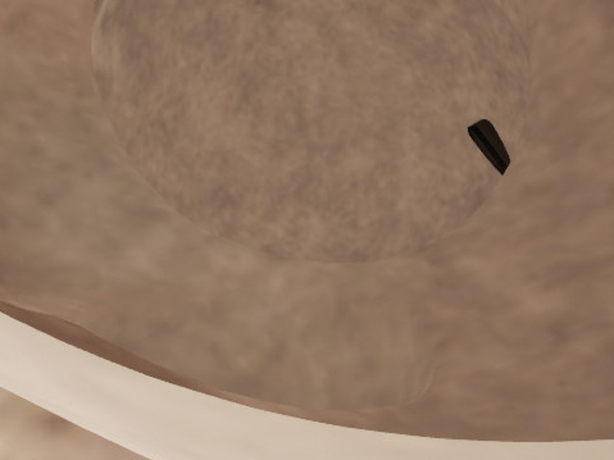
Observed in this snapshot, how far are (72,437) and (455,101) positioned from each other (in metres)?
0.153

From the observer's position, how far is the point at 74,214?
93mm

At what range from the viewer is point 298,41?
0.656 ft

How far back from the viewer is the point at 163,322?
8.8 centimetres

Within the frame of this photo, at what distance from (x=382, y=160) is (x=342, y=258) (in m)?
0.033

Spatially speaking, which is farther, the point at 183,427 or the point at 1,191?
the point at 1,191

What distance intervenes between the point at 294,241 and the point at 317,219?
0.011m

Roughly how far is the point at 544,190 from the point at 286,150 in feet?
0.417

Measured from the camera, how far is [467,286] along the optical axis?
91 millimetres

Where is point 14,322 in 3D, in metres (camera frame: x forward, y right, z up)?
(0.017, -0.007, -0.002)

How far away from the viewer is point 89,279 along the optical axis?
86 millimetres

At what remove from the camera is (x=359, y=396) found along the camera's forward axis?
91mm

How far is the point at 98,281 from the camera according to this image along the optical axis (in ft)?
0.282

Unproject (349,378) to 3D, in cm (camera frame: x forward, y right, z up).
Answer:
(9.3, 0.6, -2.0)

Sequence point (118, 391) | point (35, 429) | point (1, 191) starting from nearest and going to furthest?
1. point (118, 391)
2. point (35, 429)
3. point (1, 191)

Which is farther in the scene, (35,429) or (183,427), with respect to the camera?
(35,429)

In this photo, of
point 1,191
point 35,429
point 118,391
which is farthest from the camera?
point 1,191

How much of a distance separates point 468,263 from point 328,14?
0.397 feet

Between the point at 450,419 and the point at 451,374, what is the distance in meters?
0.010

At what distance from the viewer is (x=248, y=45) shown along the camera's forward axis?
19.8 cm

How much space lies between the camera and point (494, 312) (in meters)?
0.085

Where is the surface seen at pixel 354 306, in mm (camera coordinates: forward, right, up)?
(95, 7, -11)

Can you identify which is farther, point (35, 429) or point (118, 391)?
point (35, 429)
